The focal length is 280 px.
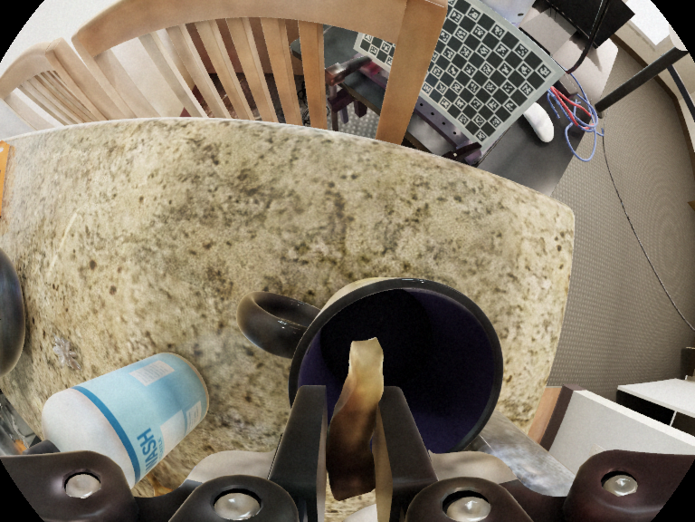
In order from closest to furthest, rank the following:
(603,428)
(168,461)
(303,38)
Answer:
(168,461) < (303,38) < (603,428)

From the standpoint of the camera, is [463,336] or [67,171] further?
[67,171]

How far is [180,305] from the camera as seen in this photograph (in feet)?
0.616

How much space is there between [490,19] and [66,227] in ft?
1.874

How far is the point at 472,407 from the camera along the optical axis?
0.100 meters

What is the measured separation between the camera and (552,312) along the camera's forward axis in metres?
0.190

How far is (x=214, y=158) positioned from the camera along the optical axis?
0.194 meters

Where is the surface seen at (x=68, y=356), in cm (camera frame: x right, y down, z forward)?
(-29.7, 10.2, 17.2)

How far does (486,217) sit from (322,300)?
139 mm

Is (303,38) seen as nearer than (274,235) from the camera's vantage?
No

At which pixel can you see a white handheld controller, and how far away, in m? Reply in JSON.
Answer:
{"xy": [537, 112], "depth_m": 0.400}

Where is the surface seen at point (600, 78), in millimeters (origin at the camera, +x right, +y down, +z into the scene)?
(771, -556, 447)

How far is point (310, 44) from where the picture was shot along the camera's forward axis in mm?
225

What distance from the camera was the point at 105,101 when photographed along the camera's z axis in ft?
0.987

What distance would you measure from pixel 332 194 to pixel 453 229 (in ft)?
0.304

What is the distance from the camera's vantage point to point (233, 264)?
19.0 cm

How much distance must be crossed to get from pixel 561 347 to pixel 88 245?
1797 millimetres

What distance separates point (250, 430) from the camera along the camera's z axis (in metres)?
0.182

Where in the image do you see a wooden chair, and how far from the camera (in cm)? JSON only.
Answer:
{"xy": [405, 27], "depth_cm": 16.2}
